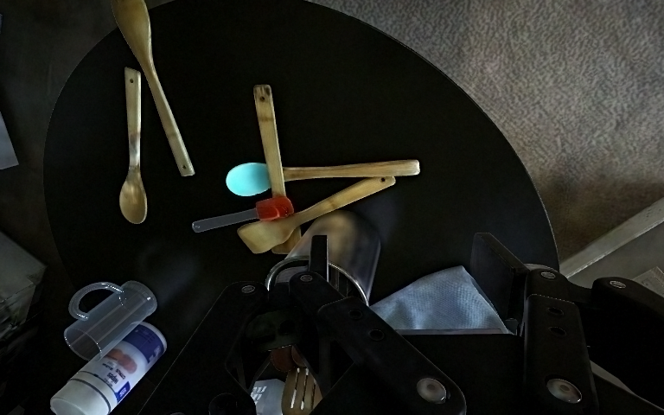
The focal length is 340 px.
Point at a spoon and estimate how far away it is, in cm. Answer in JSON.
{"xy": [413, 169], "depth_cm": 47.7}
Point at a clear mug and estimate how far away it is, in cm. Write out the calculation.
Pixel: (132, 309)
Endpoints: (82, 287), (125, 336)
Size in pixels = √((125 - 82)² + (336 - 287)²) = 65 px
Physical size ≈ 13.2 cm
Distance = focal length · physical size / size in pixels = 340 · 13.2 / 65 = 69.0 cm
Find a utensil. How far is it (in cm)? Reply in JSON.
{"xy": [282, 206], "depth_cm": 56.2}
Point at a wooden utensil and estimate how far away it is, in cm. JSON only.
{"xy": [283, 229], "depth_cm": 59.4}
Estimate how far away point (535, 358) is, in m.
0.073
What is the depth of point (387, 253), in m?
0.575
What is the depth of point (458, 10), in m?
1.037
